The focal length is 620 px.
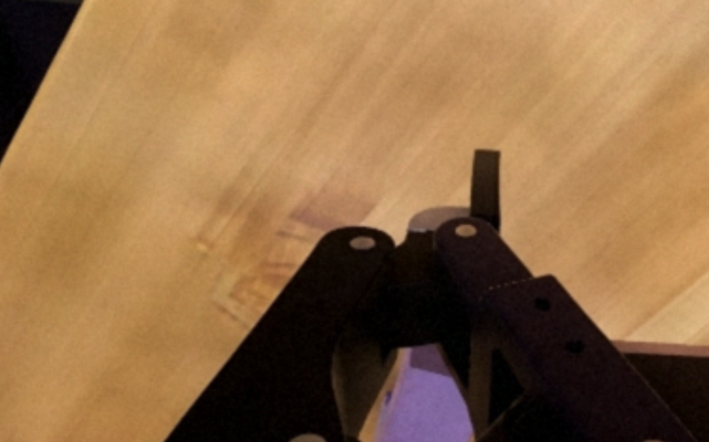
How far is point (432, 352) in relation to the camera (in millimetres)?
265

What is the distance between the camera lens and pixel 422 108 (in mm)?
236

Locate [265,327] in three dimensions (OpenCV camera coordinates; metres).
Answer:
(-0.012, 0.015, 0.095)

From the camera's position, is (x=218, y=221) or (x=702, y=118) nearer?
(x=702, y=118)

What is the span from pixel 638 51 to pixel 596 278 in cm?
10.4

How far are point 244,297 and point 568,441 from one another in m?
0.24

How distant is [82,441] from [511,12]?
320 mm

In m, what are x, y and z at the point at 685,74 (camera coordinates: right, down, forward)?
(0.122, -0.054, 0.206)

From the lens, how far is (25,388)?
36.2cm

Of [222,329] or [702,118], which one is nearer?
[702,118]

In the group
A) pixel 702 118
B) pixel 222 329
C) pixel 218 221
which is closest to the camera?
pixel 702 118

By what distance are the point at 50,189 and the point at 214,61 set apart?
99 mm

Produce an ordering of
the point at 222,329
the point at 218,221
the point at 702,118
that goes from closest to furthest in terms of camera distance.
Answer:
the point at 702,118 → the point at 218,221 → the point at 222,329

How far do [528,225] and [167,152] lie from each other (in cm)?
15.1

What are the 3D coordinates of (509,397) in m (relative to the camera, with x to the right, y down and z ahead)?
(0.025, 0.028, 0.098)

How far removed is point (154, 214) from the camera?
0.943 ft

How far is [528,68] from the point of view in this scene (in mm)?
218

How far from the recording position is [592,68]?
0.698 feet

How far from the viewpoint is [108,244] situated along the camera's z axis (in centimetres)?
30.1

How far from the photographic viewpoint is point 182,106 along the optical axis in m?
0.26

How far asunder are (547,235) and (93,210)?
194 millimetres

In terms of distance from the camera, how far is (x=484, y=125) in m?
0.23
